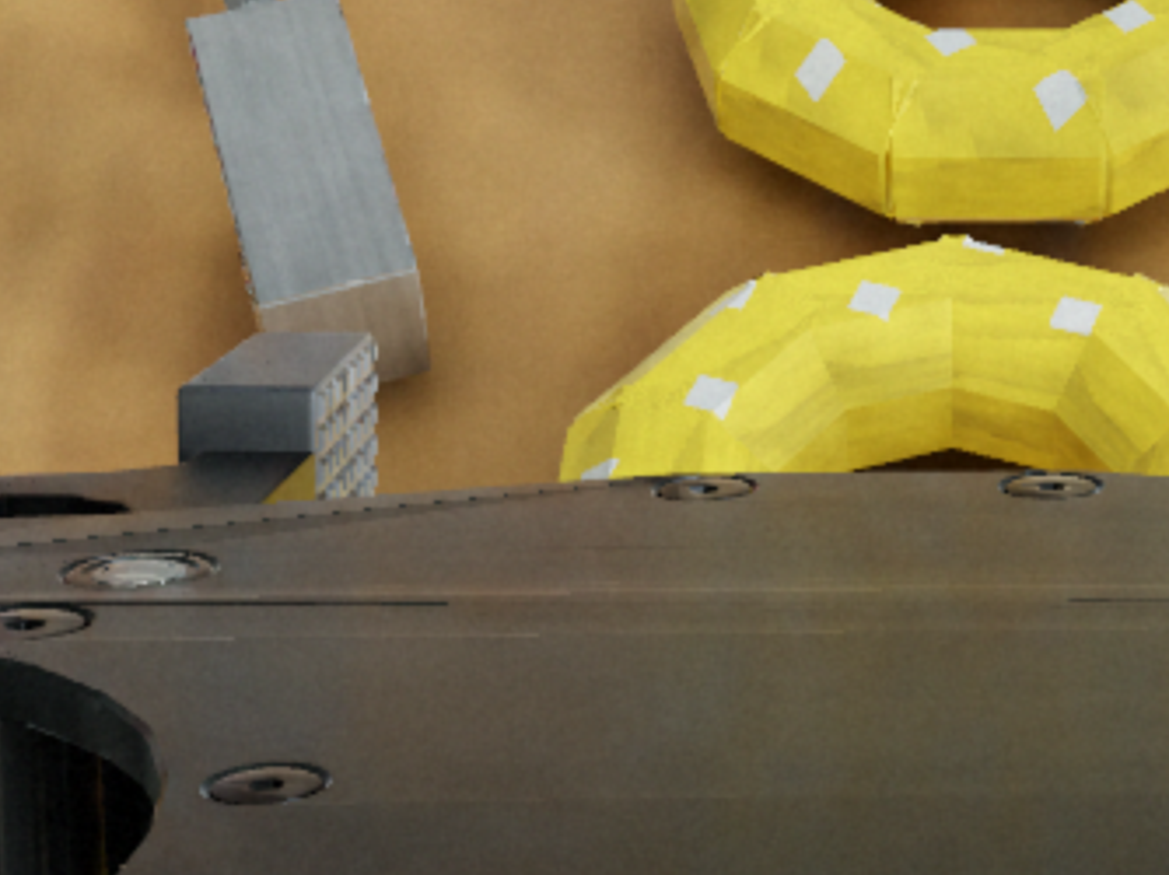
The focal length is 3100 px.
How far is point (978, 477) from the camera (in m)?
0.144
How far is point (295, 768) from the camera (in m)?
0.105
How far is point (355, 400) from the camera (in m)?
0.189
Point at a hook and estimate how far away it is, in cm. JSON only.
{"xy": [309, 274], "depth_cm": 22.9}
